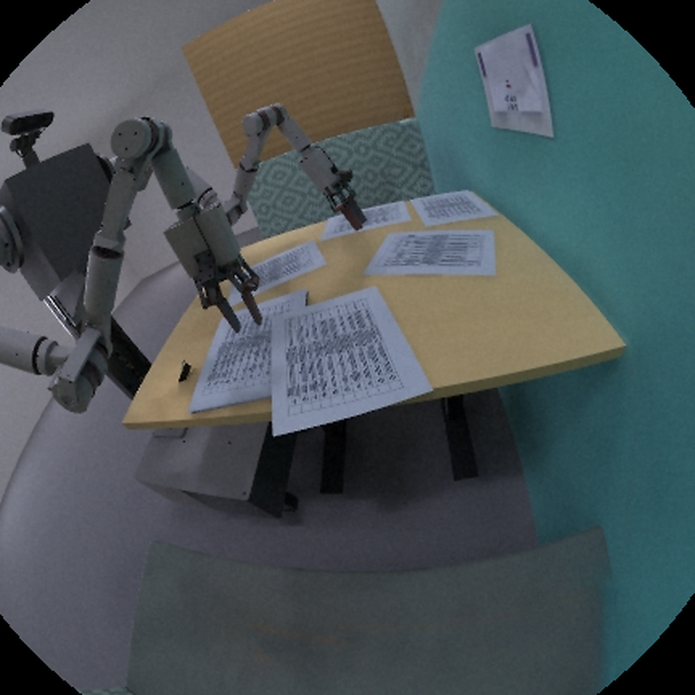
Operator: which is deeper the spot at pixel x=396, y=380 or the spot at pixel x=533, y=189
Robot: spot at pixel x=533, y=189
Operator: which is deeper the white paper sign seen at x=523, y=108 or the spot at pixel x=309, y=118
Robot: spot at pixel x=309, y=118
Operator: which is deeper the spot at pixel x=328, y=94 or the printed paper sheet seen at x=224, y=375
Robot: spot at pixel x=328, y=94
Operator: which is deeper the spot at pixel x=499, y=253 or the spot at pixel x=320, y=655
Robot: spot at pixel x=499, y=253
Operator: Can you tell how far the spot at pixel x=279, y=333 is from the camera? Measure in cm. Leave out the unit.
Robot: 52.7
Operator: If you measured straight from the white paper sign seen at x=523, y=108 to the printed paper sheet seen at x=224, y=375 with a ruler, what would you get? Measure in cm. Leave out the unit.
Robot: 77.0
